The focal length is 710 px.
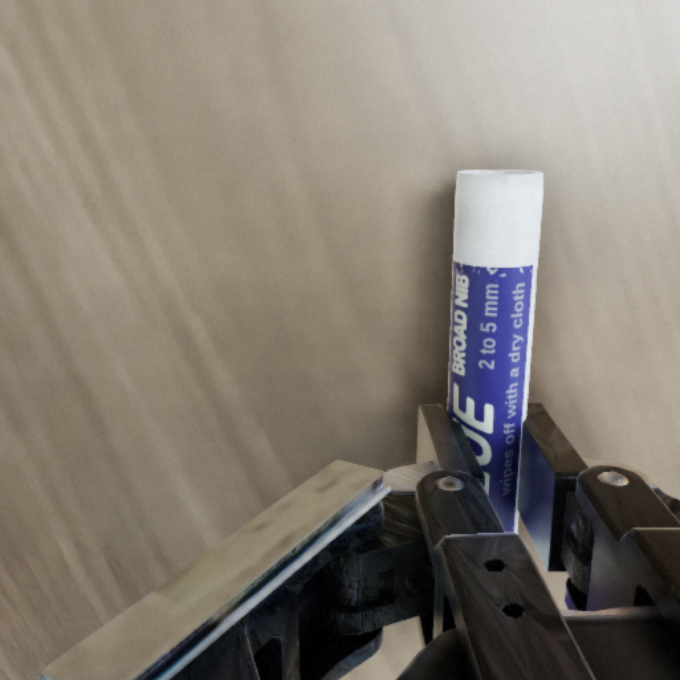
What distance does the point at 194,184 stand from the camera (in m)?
0.157

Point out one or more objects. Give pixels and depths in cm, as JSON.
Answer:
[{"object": "blue marker", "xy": [480, 248], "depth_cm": 13.8}]

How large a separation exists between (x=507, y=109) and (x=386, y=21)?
31 millimetres

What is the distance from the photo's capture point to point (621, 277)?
16.4cm

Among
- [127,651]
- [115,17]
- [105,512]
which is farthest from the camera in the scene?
[105,512]

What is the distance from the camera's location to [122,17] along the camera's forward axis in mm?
148

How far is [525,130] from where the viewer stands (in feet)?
0.508

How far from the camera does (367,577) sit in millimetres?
115

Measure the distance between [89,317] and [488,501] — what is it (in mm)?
101

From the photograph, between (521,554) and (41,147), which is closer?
(521,554)

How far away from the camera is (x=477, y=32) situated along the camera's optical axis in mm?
149

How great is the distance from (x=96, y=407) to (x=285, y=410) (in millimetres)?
45

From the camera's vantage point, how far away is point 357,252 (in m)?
0.162

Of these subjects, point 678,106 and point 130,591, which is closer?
point 678,106

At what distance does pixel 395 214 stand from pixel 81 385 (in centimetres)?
8.4

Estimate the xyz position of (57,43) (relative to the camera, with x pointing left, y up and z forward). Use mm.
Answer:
(58, 61, 149)

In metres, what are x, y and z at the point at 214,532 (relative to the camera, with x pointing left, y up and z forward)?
(0.032, -0.049, 0.181)

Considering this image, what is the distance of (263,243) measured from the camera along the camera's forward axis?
161 millimetres
